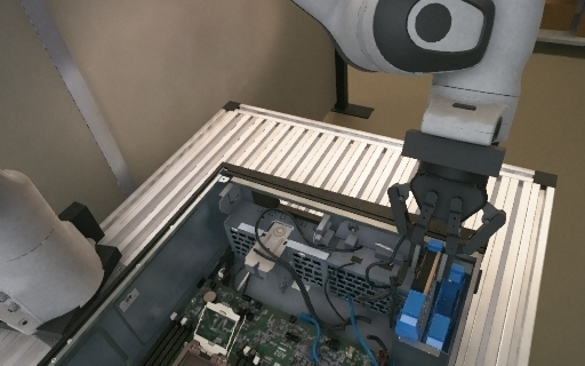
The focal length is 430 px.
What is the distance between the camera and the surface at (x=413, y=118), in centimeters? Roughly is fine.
I'd estimate 237 centimetres.
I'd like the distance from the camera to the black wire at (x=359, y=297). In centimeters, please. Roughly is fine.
Somewhere near 47 centimetres.
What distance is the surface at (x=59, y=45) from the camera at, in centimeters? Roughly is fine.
Looks like 92 centimetres.
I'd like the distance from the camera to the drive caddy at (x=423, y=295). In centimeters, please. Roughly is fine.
It's 46 centimetres away.
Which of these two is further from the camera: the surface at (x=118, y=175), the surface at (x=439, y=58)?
I think the surface at (x=118, y=175).
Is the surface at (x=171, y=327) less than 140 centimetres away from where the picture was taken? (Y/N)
Y.
